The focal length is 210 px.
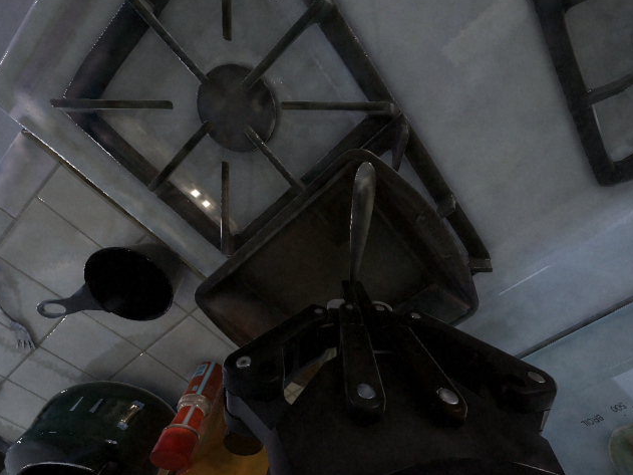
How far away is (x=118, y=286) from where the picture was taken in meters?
0.26

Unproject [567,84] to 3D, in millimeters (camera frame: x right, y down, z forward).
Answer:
(253, -154, 214)

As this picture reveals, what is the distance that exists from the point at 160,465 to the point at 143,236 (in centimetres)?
26.6

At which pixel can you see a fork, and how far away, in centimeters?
[18,326], 31.1 centimeters

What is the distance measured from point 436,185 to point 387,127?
8.7cm

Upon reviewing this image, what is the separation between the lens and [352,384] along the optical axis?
69 mm

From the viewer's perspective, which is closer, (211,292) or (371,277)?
(211,292)

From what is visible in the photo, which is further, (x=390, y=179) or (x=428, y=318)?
(x=390, y=179)

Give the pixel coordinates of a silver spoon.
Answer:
(363,188)

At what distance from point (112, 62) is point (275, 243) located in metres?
0.23

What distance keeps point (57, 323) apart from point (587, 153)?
0.72 m

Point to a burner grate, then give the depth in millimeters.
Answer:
[557, 43], 200 millimeters

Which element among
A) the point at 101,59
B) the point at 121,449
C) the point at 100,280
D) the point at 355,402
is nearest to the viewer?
the point at 355,402

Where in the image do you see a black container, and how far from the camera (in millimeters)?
[118, 269], 264 millimeters

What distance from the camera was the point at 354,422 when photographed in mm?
65

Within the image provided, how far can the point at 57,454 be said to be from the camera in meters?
0.27

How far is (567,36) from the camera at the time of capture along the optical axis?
19.8 cm

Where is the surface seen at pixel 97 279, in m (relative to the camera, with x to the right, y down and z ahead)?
(-0.250, 0.048, 0.245)

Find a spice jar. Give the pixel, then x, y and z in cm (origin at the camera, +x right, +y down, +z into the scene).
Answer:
[198,401], at (-15.7, 21.7, 28.6)

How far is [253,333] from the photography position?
0.24 metres

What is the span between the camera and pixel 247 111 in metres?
0.23

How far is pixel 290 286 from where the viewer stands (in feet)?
0.86
